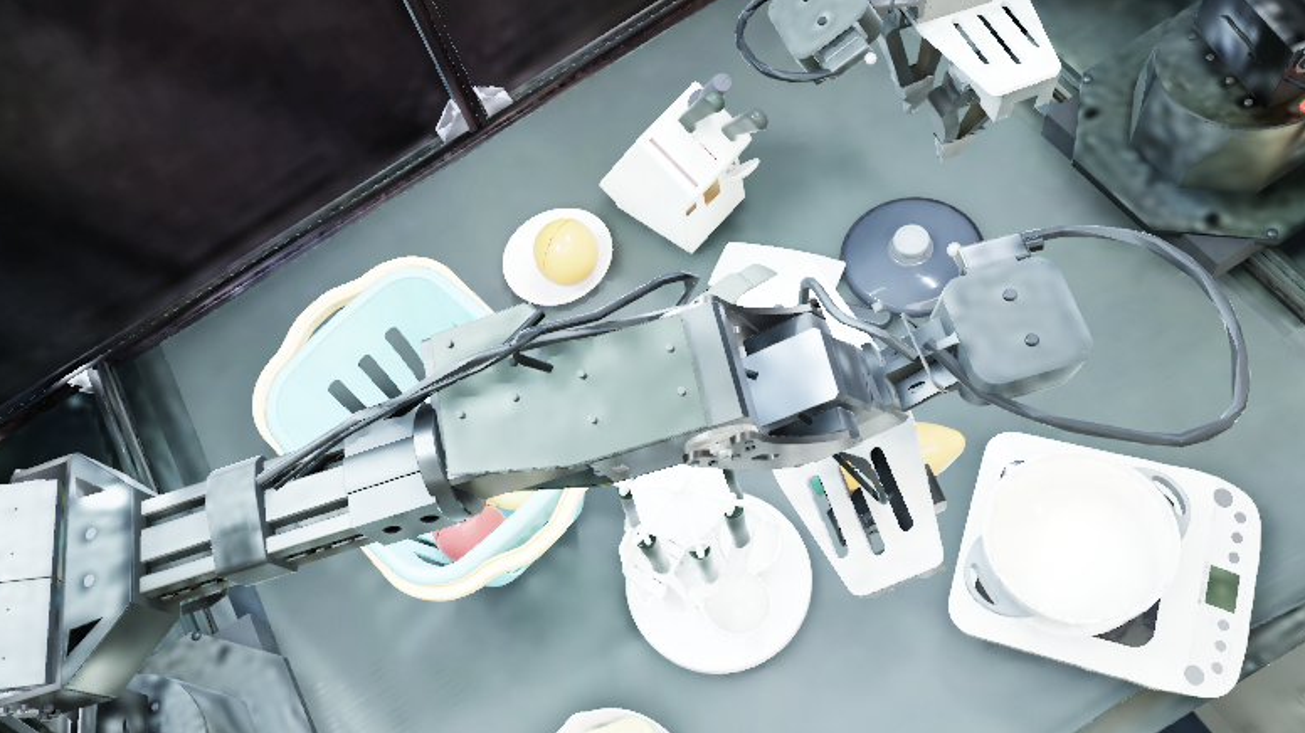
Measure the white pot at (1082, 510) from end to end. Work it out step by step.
True size ~ 12.0 cm
Edges: (1051, 631), (1103, 454)
Size in pixels = sqrt((1103 - 1051)**2 + (631 - 454)**2) = 184 px
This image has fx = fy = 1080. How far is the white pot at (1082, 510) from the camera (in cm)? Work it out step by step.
Depth = focal length * true size / size in pixels = 1080 * 12.0 / 184 = 70.4 cm
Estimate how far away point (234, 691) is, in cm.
82.8
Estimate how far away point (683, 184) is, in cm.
84.9
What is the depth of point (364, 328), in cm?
86.1
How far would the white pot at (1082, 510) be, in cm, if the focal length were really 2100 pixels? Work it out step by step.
Depth = focal length * true size / size in pixels = 2100 * 12.0 / 184 = 137.0 cm
